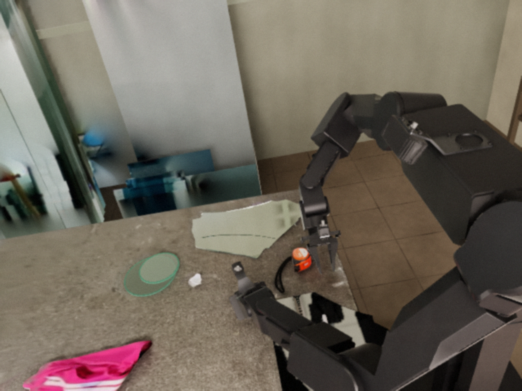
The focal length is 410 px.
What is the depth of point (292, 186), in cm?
287.7
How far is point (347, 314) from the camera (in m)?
1.059
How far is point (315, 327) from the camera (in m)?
0.798
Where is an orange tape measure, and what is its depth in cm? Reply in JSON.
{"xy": [303, 261], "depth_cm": 118.7}
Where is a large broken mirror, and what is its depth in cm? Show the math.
Pixel: (245, 222)
Endpoints: (194, 242), (294, 224)
Size in the image = √((294 − 194)² + (242 − 224)²) = 102 px
Actual size ≈ 34.4 cm
Depth = focal length × actual size ÷ size in the image = 410 × 34.4 ÷ 102 = 138.3 cm
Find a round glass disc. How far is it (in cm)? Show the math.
Pixel: (166, 270)
Endpoints: (140, 277), (177, 258)
Size in the image = √((177 − 140)² + (277 − 258)²) = 42 px
Actual size ≈ 12.8 cm
Depth = focal length × actual size ÷ size in the image = 410 × 12.8 ÷ 42 = 125.0 cm
